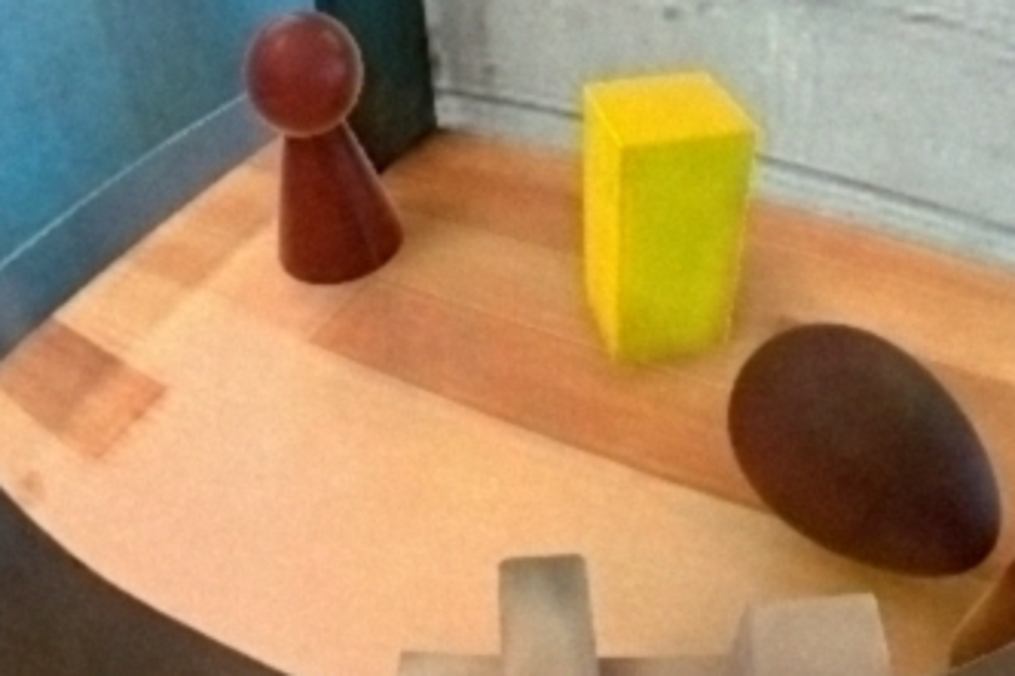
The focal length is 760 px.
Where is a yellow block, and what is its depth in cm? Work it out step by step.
Location: (652, 276)
Opposite edges: (671, 77), (671, 354)
Span in pixels = 354 - 77 = 277 px
Real span ~ 6.4 cm
Distance = focal length * real span / span in pixels = 760 * 6.4 / 277 = 17.6 cm
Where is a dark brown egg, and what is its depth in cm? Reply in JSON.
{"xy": [909, 509], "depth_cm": 11.4}
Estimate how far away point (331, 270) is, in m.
0.197
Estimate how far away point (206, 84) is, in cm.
29.9
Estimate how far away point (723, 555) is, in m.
0.140
